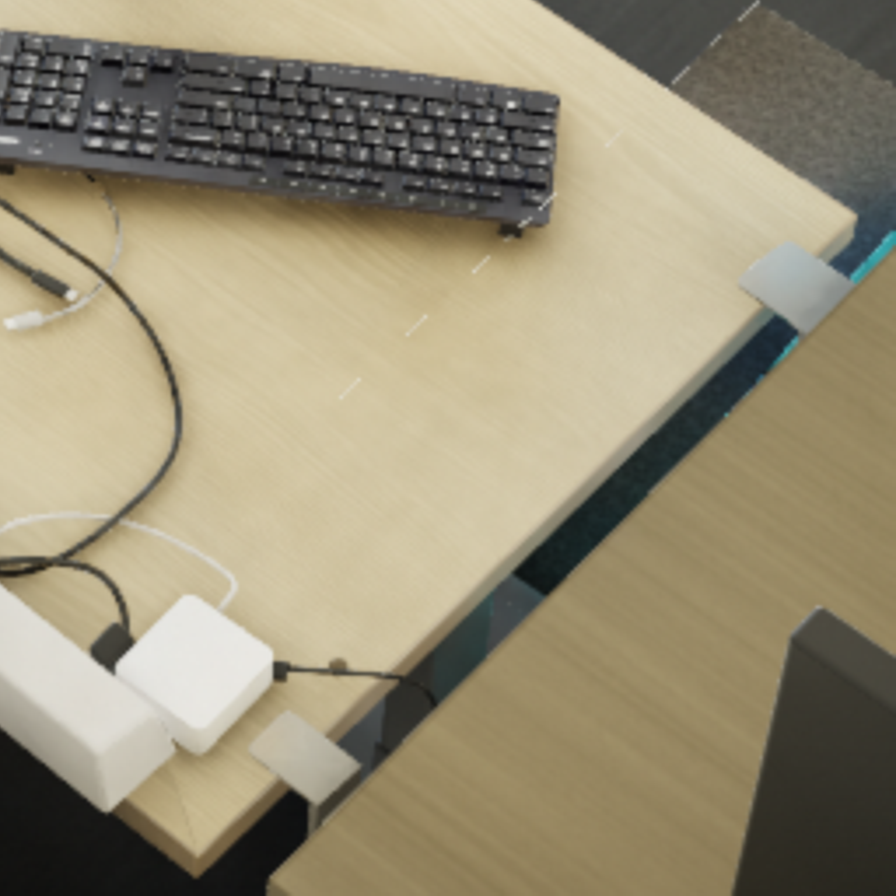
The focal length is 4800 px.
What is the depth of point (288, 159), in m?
3.563
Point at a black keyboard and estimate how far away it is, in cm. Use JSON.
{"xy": [418, 148], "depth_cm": 356.3}
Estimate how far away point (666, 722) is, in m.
3.249
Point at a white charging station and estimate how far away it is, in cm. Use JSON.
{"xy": [33, 701], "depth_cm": 324.4}
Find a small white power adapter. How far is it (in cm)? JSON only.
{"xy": [204, 694], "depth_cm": 327.7}
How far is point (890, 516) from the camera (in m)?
3.349
